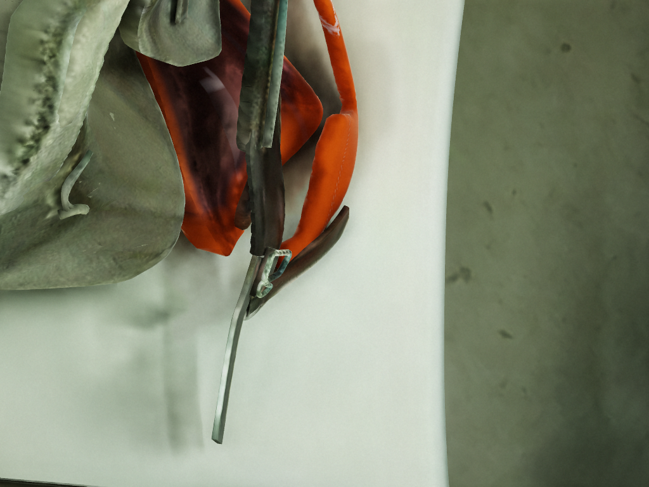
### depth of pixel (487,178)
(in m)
Its depth is about 1.66 m.

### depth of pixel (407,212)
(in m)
Its depth is about 1.01 m.

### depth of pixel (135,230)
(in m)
Its depth is about 0.89 m.

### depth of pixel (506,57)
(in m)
Its depth is about 1.70 m.

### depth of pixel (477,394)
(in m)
Its depth is about 1.61 m.

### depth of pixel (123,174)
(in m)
Its depth is about 0.88 m.

